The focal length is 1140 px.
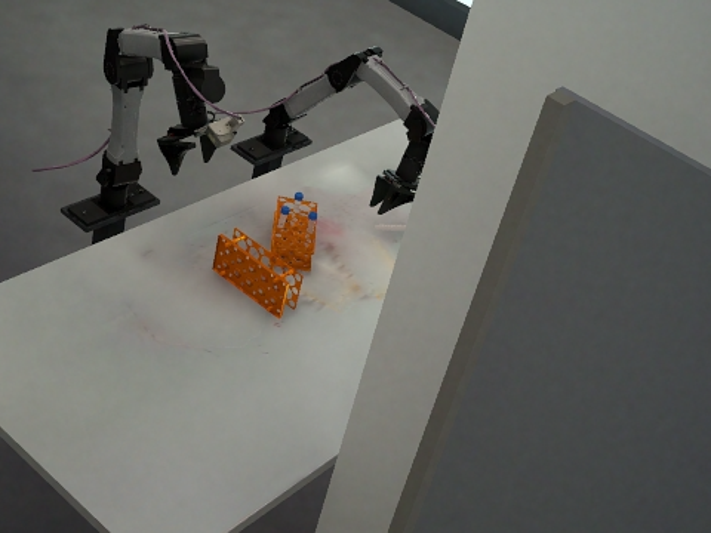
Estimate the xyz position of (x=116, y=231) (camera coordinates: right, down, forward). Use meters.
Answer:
(-0.582, -0.085, 2.781)

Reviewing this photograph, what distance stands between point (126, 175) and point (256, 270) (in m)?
0.390

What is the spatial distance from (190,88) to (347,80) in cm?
62.5

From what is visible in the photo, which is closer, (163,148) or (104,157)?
(163,148)

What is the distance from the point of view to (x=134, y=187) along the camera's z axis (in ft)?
9.217

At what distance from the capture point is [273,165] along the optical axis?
3152mm

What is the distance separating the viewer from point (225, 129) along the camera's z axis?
230.7cm

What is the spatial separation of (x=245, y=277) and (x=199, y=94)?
1.689 ft

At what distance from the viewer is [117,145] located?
260.1 cm

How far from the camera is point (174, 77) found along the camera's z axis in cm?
232.5

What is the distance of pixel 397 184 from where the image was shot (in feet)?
9.120

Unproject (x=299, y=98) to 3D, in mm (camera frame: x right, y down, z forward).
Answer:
(-145, -438, 2975)

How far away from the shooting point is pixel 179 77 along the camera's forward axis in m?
2.316

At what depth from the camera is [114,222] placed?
9.047ft

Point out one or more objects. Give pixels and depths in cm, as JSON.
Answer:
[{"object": "orange rack", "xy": [239, 252], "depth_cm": 257.5}]

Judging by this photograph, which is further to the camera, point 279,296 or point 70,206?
point 70,206

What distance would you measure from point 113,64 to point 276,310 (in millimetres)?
645

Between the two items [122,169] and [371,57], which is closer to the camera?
[122,169]
